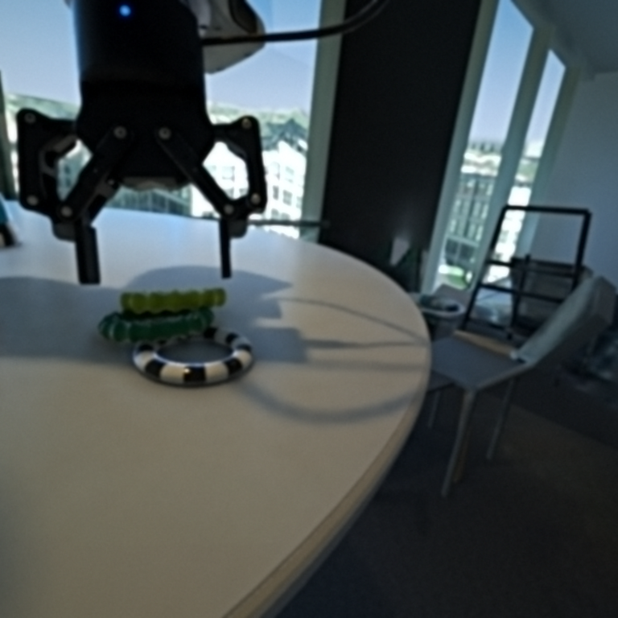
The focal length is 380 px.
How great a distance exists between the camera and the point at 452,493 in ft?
4.706

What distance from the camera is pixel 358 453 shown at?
0.480 feet

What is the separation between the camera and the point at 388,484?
1.442 meters

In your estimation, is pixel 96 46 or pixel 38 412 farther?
pixel 96 46

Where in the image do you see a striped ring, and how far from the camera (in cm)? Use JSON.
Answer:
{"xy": [147, 365], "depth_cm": 17.9}

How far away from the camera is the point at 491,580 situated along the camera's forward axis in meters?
1.121

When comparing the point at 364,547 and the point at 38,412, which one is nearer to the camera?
the point at 38,412

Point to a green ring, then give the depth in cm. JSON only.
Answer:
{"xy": [128, 326], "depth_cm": 19.6}

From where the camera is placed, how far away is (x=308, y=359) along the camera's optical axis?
219 mm

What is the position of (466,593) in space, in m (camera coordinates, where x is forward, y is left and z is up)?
(1.077, -0.448, -0.810)

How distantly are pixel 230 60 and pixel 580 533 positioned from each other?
68.59 inches

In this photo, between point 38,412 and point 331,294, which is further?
point 331,294

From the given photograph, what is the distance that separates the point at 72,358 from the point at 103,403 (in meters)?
0.049

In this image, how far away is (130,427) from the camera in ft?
0.480

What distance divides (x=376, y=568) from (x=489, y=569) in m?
0.354

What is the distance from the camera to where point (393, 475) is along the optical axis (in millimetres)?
1494

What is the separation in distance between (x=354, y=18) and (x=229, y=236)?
0.492ft

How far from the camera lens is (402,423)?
0.170 m

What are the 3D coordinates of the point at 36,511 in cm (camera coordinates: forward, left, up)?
(10.8, 7.8, -5.8)
